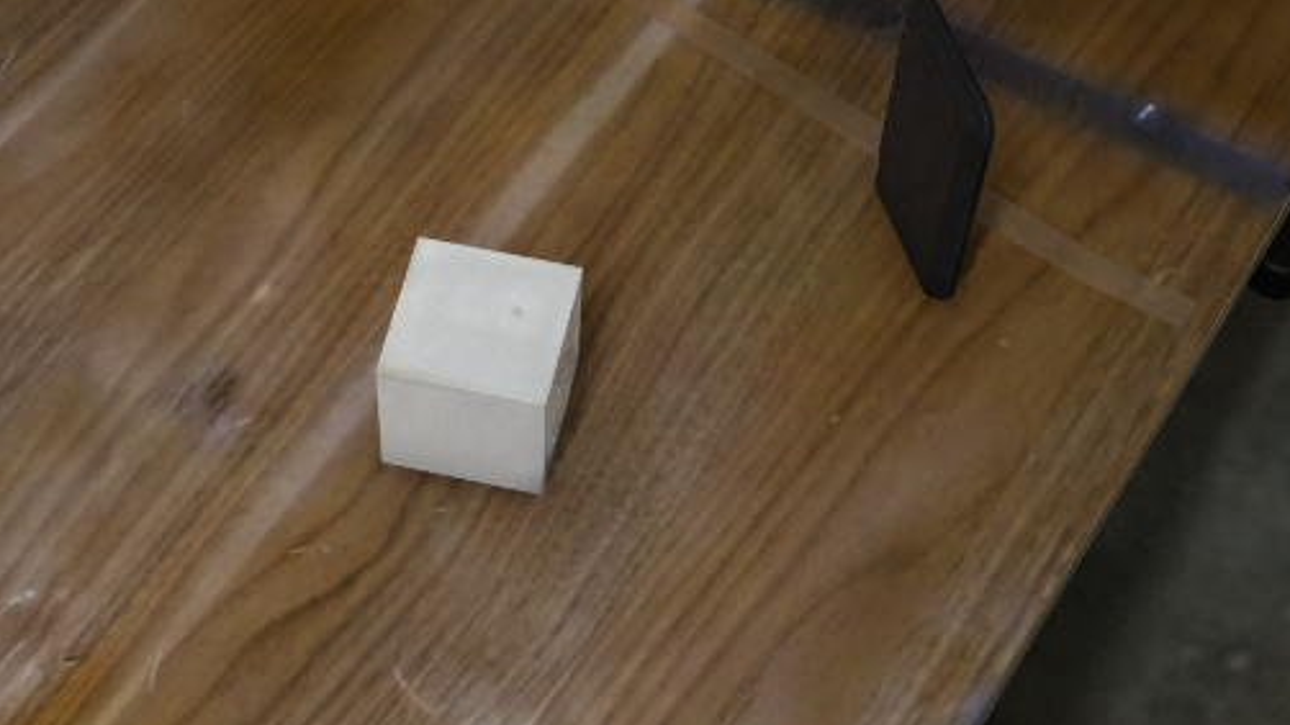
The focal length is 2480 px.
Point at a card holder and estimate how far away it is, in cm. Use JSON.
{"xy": [931, 68], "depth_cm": 77.8}
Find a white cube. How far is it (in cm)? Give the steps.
Position in the image: (489, 350)
Edge pixels: (454, 476), (499, 252)
Apparent span = sqrt((499 - 454)^2 + (476 - 252)^2) = 228 px
True span: about 7.3 cm
Distance from the camera = focal length * true span / apparent span = 2480 * 7.3 / 228 = 79.4 cm
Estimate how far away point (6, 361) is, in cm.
83.0
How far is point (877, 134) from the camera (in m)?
0.873
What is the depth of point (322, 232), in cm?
85.7
